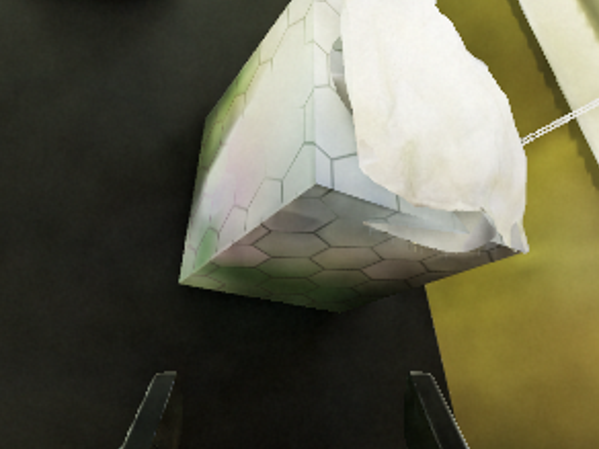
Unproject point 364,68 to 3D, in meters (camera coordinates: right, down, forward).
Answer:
(0.024, -0.060, 0.157)

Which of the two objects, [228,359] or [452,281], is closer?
[228,359]

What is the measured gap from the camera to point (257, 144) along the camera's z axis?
0.187m

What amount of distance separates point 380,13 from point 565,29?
29.0 centimetres

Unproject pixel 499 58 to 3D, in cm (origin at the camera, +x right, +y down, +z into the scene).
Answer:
(20.3, -17.4, 42.9)

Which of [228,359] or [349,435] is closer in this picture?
[228,359]

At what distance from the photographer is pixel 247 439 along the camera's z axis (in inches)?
9.20

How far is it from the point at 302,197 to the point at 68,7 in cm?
21.8

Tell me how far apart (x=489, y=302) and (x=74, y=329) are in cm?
35.8

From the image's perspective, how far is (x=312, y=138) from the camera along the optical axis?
14.5 cm

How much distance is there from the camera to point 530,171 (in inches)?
15.77

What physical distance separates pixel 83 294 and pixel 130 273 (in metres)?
0.023

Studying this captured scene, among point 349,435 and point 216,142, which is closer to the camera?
point 216,142

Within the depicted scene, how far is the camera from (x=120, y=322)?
21.5 cm

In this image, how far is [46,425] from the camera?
0.619ft

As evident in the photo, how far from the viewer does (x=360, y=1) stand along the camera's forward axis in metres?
0.169

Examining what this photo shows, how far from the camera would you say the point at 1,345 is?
187 mm

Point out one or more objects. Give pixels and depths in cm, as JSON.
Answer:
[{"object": "crumpled tissue", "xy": [413, 99], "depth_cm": 16.3}, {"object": "tissue box", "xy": [275, 232], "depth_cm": 17.3}]
